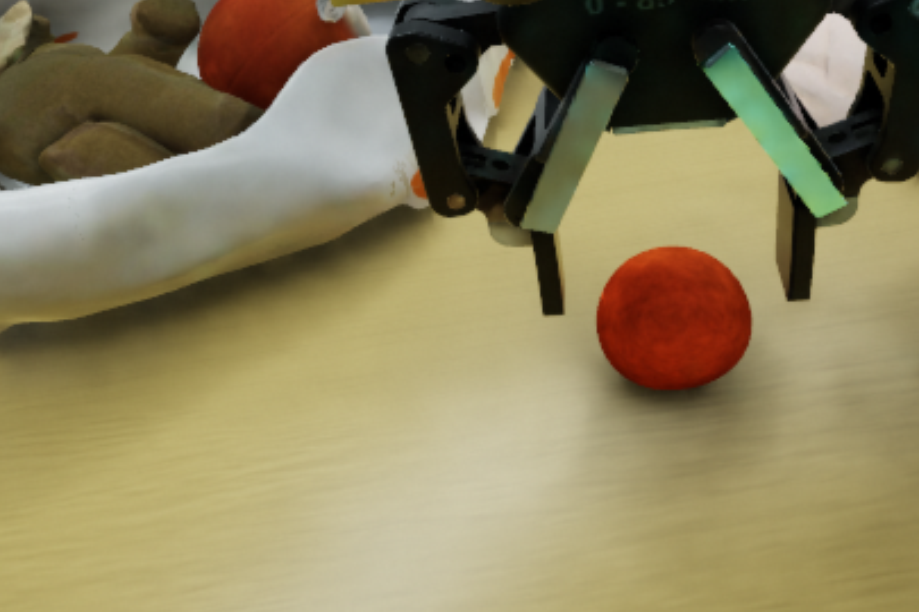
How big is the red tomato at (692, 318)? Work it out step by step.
True size ≈ 4.8 cm
Opposite edges: (596, 318), (750, 318)
Size in the image = 750 − 596 = 154 px
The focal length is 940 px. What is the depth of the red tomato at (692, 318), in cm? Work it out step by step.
Depth = focal length × true size ÷ size in the image = 940 × 4.8 ÷ 154 = 29.3 cm
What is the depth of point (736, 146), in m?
0.422
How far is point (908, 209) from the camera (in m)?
0.370
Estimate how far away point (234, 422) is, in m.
0.324
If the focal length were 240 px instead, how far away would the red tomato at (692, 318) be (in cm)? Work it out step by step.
Depth = focal length × true size ÷ size in the image = 240 × 4.8 ÷ 154 = 7.5 cm
